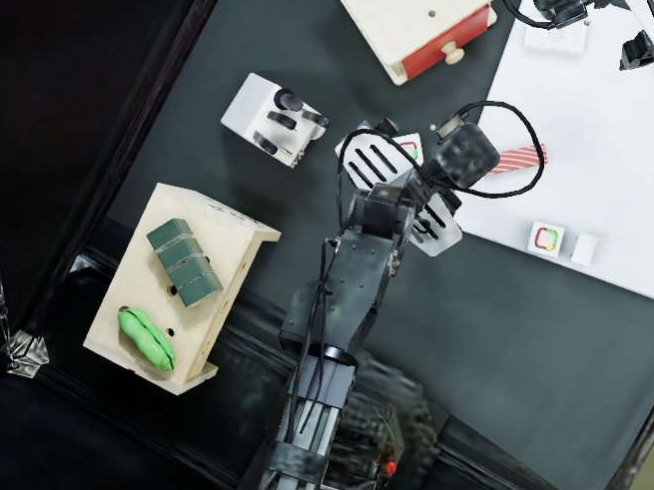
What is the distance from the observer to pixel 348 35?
0.984 m

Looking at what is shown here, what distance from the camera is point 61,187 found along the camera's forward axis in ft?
3.121

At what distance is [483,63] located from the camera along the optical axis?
37.55 inches

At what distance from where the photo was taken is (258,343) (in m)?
0.981

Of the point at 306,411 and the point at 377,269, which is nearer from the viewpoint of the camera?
the point at 306,411

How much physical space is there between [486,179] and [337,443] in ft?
1.190

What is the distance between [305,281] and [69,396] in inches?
13.42

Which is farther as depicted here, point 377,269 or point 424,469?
point 424,469

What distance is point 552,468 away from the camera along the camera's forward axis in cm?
93.3

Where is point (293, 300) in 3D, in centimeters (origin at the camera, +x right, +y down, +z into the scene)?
(-2.7, 4.5, 63.3)

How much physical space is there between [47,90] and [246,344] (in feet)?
1.253

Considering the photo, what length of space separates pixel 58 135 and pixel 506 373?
1.955 ft

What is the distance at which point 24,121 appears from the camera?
818 millimetres

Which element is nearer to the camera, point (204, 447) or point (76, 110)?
point (76, 110)

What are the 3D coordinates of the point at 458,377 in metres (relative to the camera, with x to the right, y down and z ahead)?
(0.163, 0.164, 0.954)

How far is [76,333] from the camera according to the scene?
104.4 centimetres

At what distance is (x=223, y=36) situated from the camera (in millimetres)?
1013
